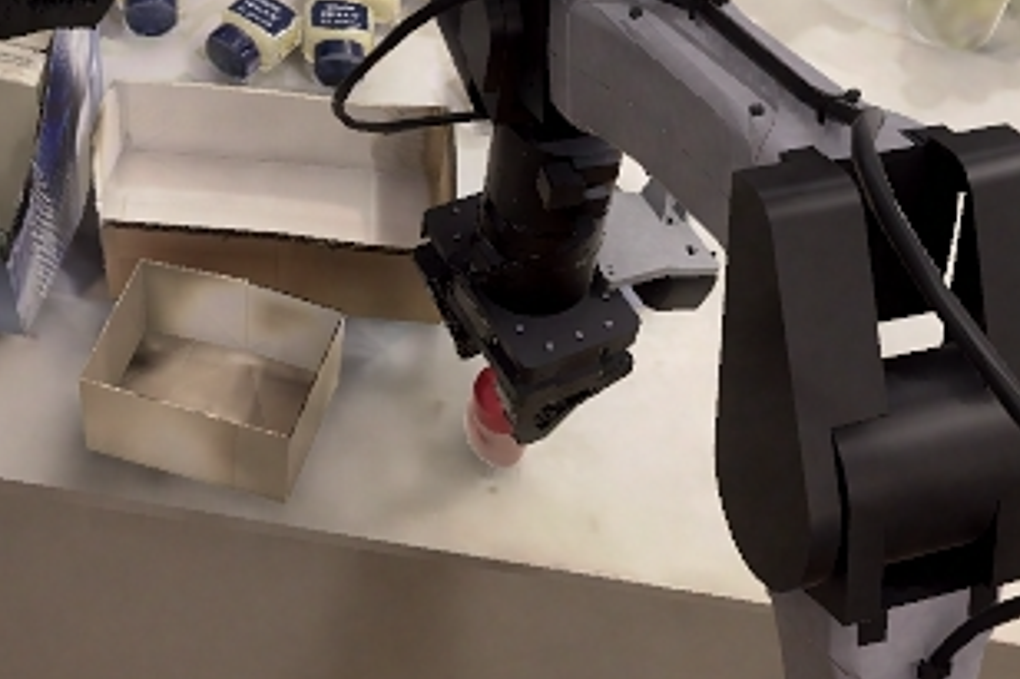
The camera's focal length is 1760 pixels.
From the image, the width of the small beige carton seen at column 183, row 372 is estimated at 4.7 inches.
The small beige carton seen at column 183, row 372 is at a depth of 36.5 inches.
